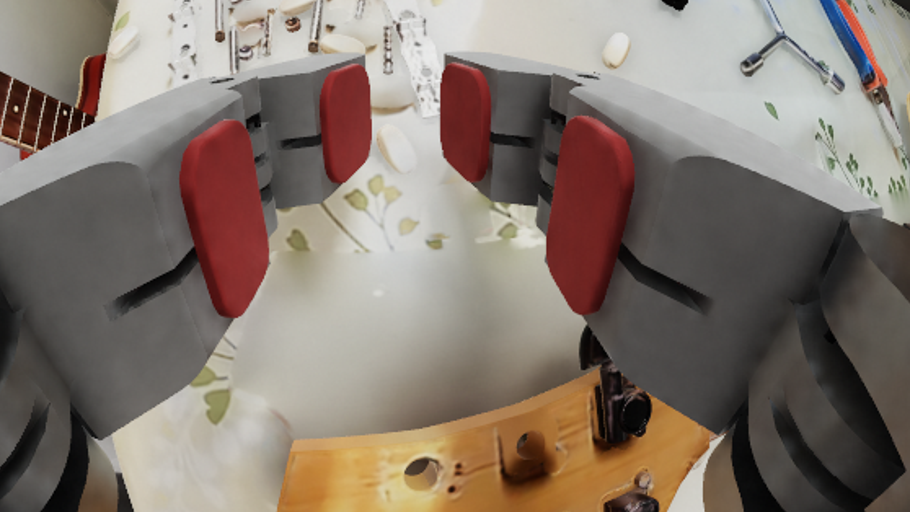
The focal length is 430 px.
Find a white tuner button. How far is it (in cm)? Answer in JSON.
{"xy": [392, 150], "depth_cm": 16.1}
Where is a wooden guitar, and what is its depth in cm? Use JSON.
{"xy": [540, 504], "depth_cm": 11.5}
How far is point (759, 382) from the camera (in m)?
0.036
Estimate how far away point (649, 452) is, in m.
0.123
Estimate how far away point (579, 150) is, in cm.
6.2
